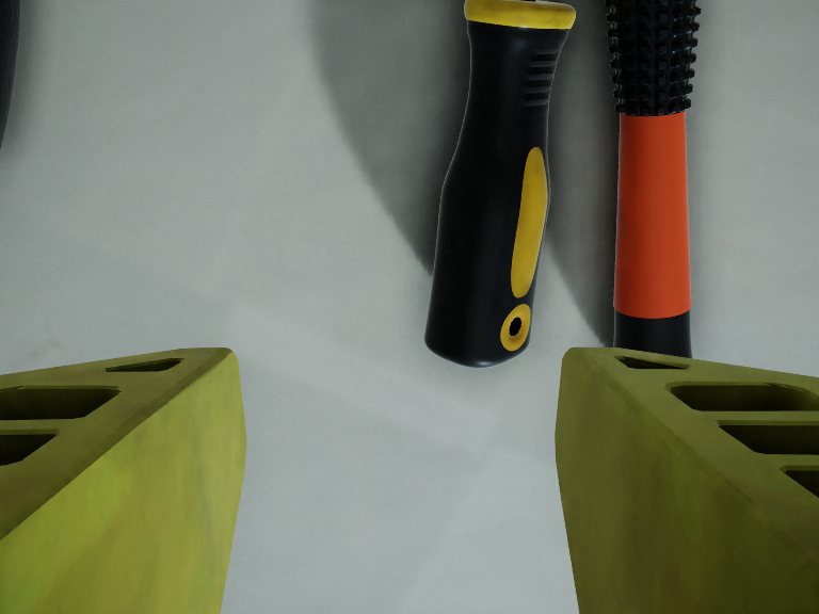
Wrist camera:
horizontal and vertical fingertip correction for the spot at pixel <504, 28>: right 1 cm and up 3 cm
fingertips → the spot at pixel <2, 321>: 9 cm
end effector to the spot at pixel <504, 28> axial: 4 cm
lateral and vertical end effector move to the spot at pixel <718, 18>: right 5 cm and up 3 cm
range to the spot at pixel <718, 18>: 14 cm
